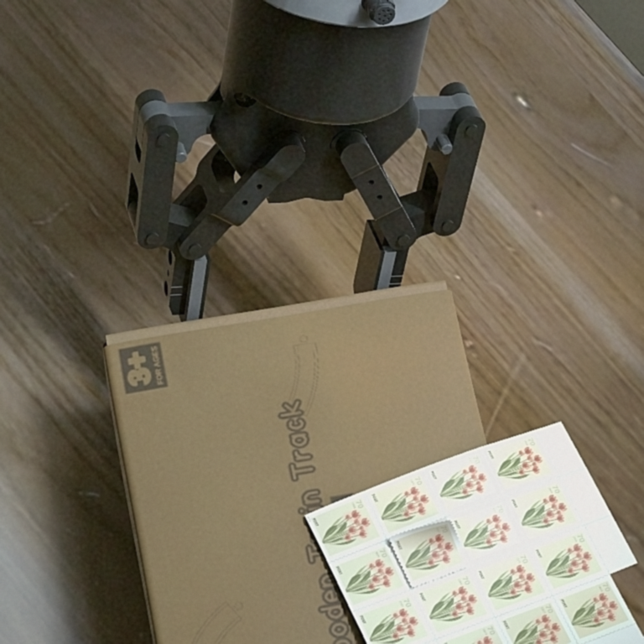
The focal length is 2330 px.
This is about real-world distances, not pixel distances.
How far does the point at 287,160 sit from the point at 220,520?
141mm

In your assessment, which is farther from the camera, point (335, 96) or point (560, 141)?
point (560, 141)

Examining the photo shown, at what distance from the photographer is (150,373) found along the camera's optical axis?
0.932 meters

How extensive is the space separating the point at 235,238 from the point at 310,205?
41 mm

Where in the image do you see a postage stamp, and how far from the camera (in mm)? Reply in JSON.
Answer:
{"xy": [435, 558], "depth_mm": 893}

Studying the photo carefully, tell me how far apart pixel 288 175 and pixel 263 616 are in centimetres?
17.0

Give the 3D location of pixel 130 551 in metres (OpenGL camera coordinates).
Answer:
(-0.080, -0.096, -0.973)

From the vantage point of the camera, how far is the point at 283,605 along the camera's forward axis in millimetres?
886

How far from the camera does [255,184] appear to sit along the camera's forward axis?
0.903 m

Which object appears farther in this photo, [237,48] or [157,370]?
[157,370]

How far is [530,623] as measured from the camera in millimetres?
885

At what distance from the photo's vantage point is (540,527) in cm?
90.6

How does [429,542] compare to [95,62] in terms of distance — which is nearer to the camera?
[429,542]

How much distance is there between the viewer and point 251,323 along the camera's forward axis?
37.13 inches

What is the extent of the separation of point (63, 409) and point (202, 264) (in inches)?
4.25

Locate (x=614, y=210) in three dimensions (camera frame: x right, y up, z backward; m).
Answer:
(0.139, 0.053, -1.109)

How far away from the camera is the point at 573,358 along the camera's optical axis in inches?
42.01

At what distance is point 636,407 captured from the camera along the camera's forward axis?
106.4 cm
